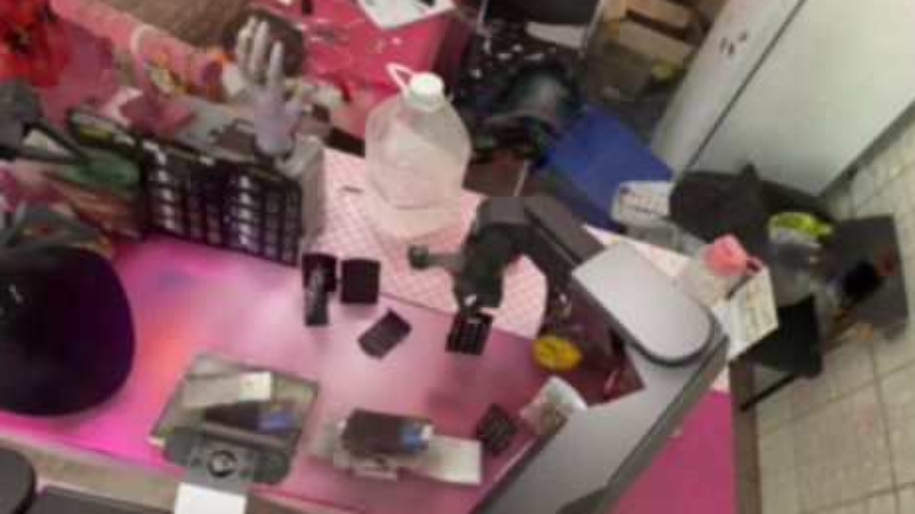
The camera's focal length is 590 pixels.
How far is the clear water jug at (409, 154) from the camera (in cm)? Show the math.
Real size ≈ 17.1 cm
Opposite edges: (365, 143), (466, 168)
Size in the image = √((466 - 365)² + (168 - 143)²) = 104 px
Distance = focal length · real size / size in the image = 590 · 17.1 / 104 = 97.0 cm
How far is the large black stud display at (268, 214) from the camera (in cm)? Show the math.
Real size ≈ 11.7 cm
Opposite edges: (228, 211), (301, 217)
Size in the image = √((301 - 228)² + (217 - 211)²) = 73 px
Distance = focal length · real size / size in the image = 590 · 11.7 / 73 = 94.6 cm
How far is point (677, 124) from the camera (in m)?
2.367
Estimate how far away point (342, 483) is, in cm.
84.3
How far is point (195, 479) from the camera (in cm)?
45.4
